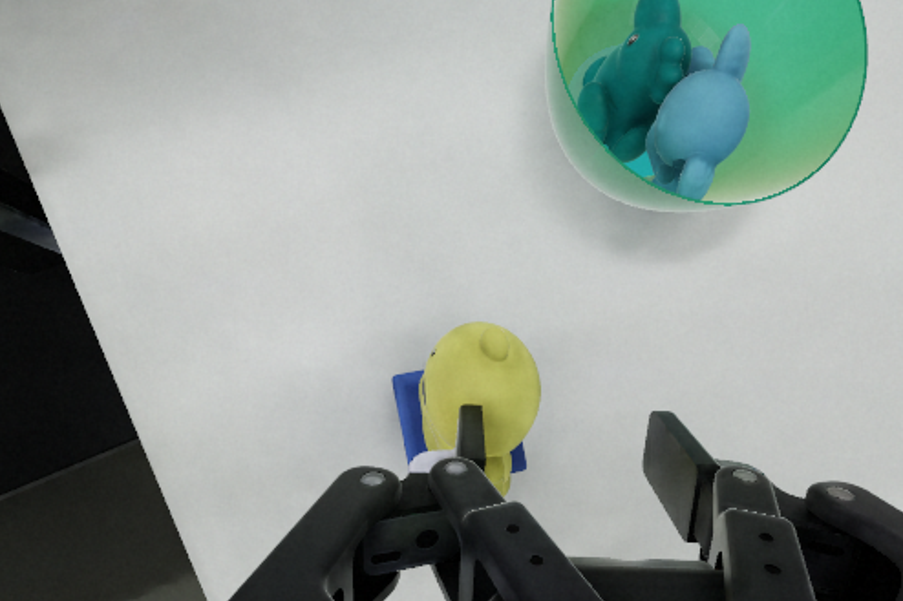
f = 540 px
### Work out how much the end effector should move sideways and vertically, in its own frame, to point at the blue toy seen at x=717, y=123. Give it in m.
right by 0.077, up by 0.098

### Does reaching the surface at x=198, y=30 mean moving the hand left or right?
left

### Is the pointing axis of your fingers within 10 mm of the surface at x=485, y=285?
No

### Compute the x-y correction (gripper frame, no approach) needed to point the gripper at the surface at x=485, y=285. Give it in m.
left by 0.020, up by 0.017

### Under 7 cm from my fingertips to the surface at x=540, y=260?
No

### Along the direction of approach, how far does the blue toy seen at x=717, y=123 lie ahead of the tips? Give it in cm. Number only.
9.8

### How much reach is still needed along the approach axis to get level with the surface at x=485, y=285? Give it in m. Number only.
0.146

